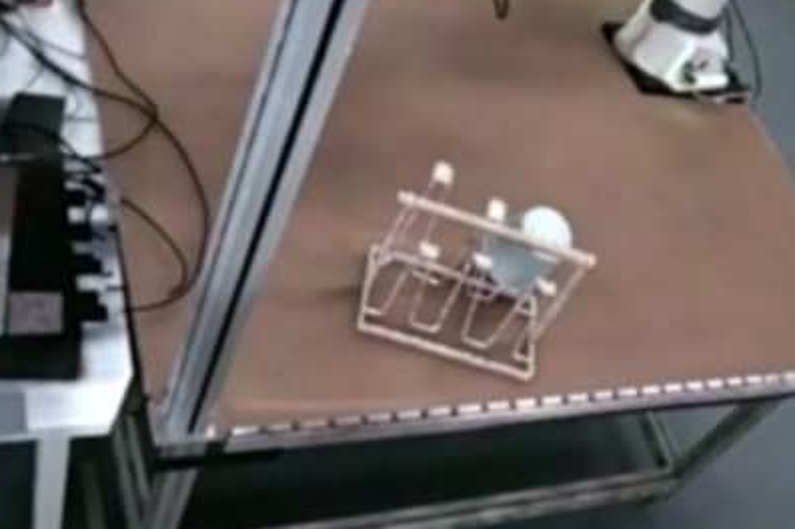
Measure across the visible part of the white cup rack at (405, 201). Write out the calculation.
Real span ≈ 19.2 cm
Edges: (426, 349), (506, 210)
Apparent span = √((506 - 426)² + (349 - 210)²) = 160 px
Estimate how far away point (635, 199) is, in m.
1.491
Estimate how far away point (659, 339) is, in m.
1.345
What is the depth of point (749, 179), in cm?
161.1
